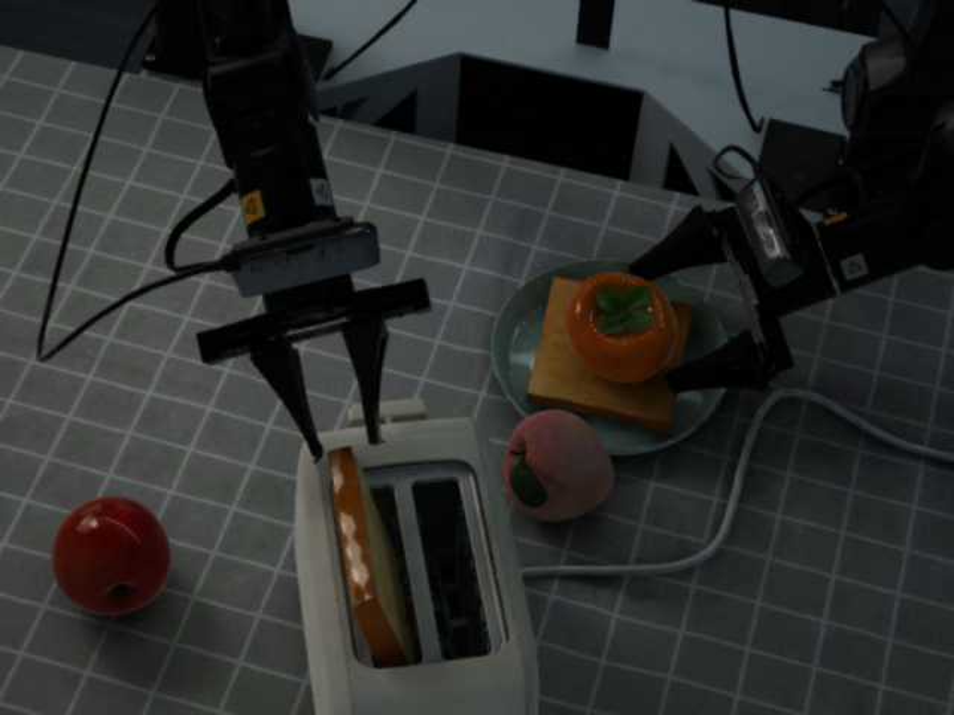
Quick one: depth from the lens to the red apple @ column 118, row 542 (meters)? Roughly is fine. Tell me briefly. 1.3 metres, roughly.
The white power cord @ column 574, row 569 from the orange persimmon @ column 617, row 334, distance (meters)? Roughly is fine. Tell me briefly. Straight line: 0.2 metres.
